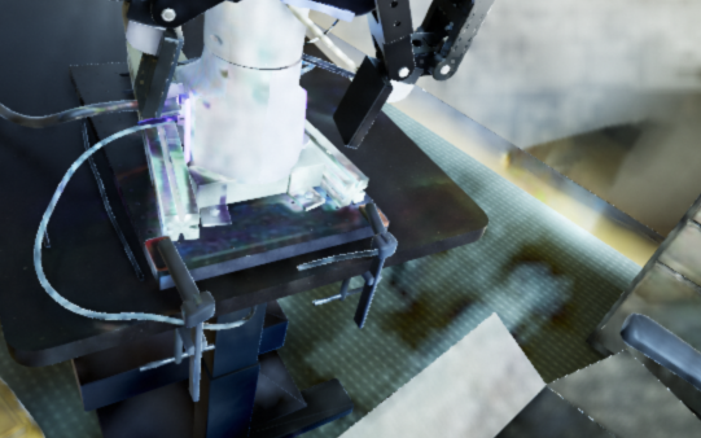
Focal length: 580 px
the spot at pixel (91, 82) vs the spot at pixel (196, 99) nearer	spot at pixel (196, 99)
closest between the black office chair located at (657, 345) and the spot at pixel (403, 354)	black office chair located at (657, 345)
camera depth of the spot at pixel (640, 294) (millimeters)	1535
the spot at pixel (52, 402) distance from viewpoint (millimeters)	1251
